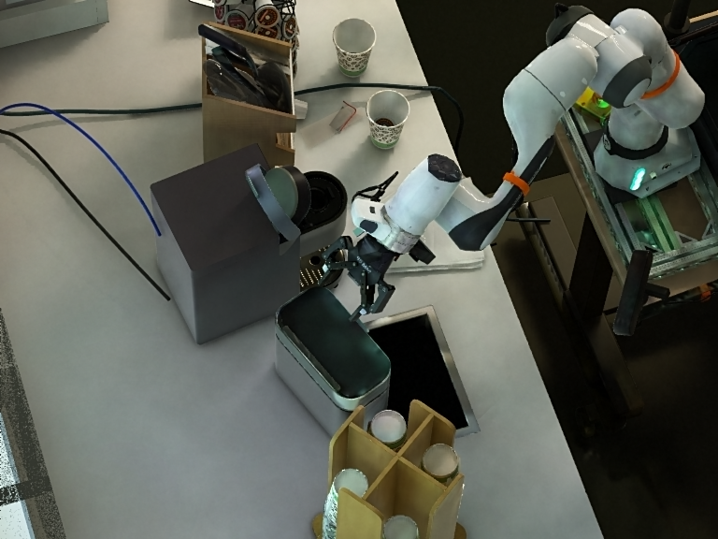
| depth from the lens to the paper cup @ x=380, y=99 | 5.00 m |
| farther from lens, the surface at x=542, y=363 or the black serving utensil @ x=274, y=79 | the surface at x=542, y=363 |
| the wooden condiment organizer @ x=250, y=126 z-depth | 4.72 m |
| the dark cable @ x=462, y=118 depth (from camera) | 5.24 m |
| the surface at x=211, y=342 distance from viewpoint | 4.84 m |
